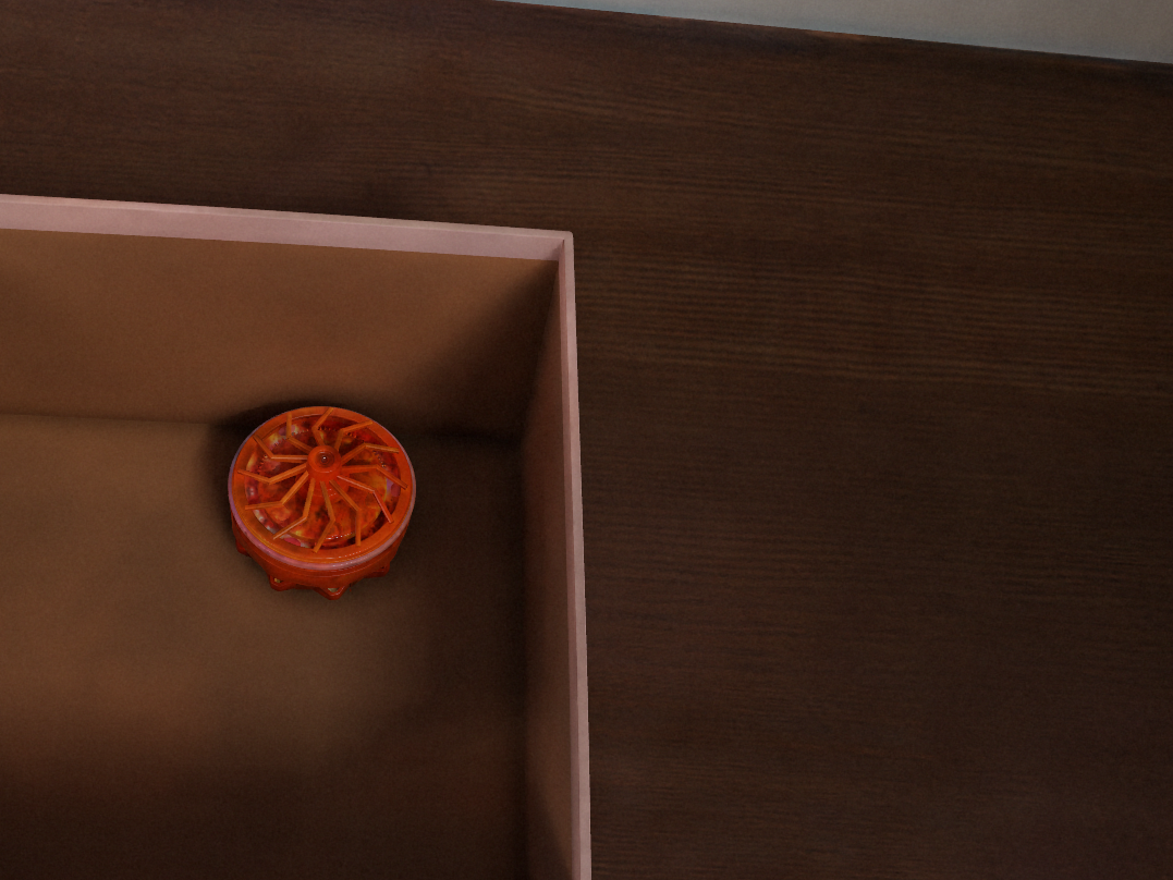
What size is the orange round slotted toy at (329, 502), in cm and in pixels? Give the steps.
Actual span ≈ 5.1 cm
Edge pixels: (227, 485), (410, 516)
Span in the image = √((410 − 227)² + (516 − 485)²) = 186 px
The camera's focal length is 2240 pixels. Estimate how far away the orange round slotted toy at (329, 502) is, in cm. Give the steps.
Depth = focal length × actual span / span in the image = 2240 × 5.1 / 186 = 61.4 cm
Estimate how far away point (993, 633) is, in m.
0.650
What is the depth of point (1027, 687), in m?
0.642
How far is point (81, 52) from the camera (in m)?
0.732
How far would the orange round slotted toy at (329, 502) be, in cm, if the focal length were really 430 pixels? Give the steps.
Depth = focal length × actual span / span in the image = 430 × 5.1 / 186 = 11.8 cm
